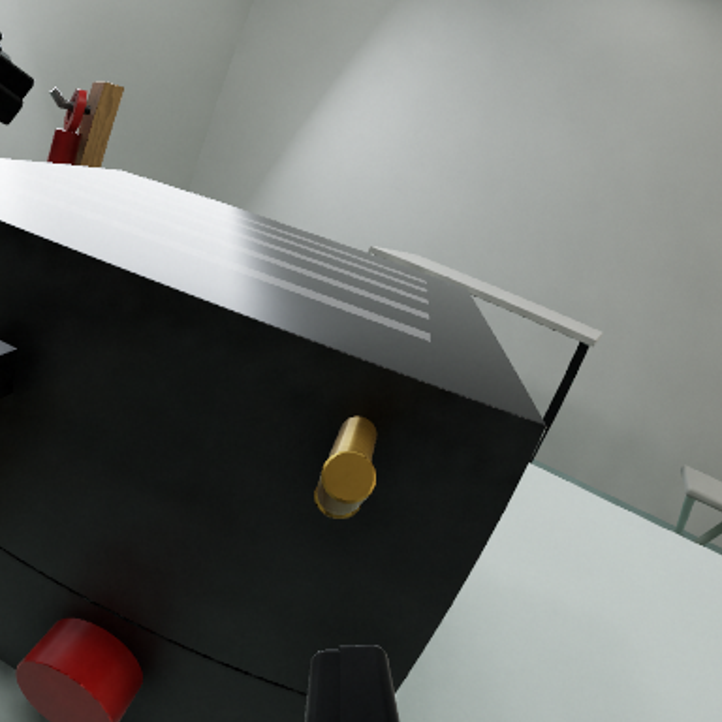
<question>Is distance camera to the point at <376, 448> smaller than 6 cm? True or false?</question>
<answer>false</answer>
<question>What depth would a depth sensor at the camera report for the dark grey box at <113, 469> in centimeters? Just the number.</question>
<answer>9.7</answer>
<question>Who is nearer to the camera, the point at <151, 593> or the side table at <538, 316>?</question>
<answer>point at <151, 593></answer>
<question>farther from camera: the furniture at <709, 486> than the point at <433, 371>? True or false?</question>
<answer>true</answer>
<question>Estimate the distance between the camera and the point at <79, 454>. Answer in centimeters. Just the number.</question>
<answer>9.7</answer>
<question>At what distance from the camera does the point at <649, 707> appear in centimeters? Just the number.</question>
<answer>19.0</answer>
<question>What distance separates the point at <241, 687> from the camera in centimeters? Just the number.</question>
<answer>10.8</answer>
